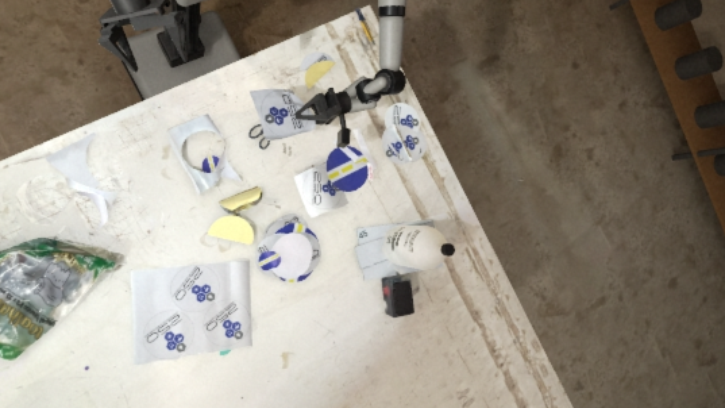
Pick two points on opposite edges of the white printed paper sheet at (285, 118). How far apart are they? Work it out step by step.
Actual span: about 12.3 cm
Edge pixels: (276, 89), (292, 136)
Apparent span = sqrt((292 - 276)^2 + (136 - 89)^2) = 50 px
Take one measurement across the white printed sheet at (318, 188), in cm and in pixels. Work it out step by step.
Actual span: about 13.3 cm
Edge pixels: (308, 168), (329, 210)
Apparent span = sqrt((329 - 308)^2 + (210 - 168)^2) = 47 px
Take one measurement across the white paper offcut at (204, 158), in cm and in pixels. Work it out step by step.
Actual span: about 18.2 cm
Edge pixels: (188, 120), (215, 183)
Apparent span = sqrt((215 - 188)^2 + (183 - 120)^2) = 69 px
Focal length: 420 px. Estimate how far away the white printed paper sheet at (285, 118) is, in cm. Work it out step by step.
Depth = focal length * actual span / apparent span = 420 * 12.3 / 50 = 103.3 cm
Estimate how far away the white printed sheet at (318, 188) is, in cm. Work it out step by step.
Depth = focal length * actual span / apparent span = 420 * 13.3 / 47 = 118.9 cm
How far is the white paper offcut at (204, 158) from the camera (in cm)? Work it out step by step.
Depth = focal length * actual span / apparent span = 420 * 18.2 / 69 = 110.8 cm
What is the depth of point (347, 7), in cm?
232.3
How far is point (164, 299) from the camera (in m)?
1.055
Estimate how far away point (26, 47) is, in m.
1.813
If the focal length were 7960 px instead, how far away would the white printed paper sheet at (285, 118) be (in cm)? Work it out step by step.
Depth = focal length * actual span / apparent span = 7960 * 12.3 / 50 = 1958.2 cm
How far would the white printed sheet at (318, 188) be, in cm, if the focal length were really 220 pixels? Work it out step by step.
Depth = focal length * actual span / apparent span = 220 * 13.3 / 47 = 62.3 cm
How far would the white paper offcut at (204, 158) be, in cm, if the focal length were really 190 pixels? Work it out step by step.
Depth = focal length * actual span / apparent span = 190 * 18.2 / 69 = 50.1 cm
